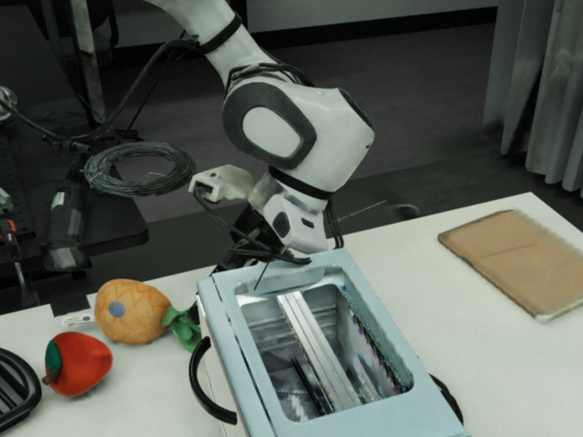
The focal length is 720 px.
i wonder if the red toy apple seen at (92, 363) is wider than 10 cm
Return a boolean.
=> False
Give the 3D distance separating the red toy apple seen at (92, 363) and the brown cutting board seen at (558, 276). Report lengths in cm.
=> 71.4
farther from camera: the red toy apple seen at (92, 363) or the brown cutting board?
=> brown cutting board
